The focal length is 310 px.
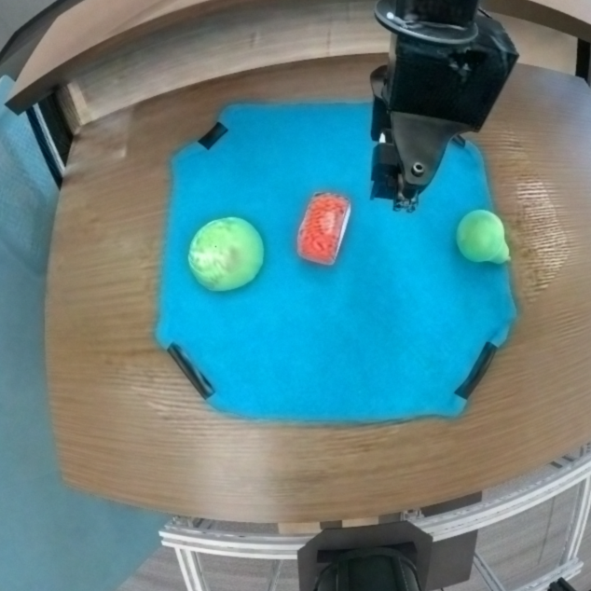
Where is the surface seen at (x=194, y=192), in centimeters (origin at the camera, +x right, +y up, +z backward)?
(-9.4, 9.6, -26.4)

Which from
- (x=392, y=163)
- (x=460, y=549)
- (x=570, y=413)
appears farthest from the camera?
(x=460, y=549)

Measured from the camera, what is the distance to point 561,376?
20.4 cm

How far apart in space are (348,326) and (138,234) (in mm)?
213

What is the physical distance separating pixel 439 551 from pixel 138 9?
2.908 feet

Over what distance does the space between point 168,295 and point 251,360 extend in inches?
3.63

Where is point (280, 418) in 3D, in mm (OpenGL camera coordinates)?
(-11, -96, -226)

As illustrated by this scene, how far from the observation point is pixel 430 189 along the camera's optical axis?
24.0 cm

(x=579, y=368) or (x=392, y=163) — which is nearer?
(x=392, y=163)

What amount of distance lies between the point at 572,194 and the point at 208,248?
1.244 feet

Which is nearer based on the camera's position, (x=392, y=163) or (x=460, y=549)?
(x=392, y=163)

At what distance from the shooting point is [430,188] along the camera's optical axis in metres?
0.240

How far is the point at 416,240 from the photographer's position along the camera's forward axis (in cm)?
23.5

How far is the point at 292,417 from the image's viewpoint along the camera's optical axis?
0.740 ft

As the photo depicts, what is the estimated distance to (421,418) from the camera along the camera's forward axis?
0.217 meters

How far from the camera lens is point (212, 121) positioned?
27.9cm

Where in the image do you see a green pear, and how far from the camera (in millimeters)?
(473, 238), 197 millimeters

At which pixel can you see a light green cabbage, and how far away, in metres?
(245, 262), 0.228 metres

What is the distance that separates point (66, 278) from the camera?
0.271m
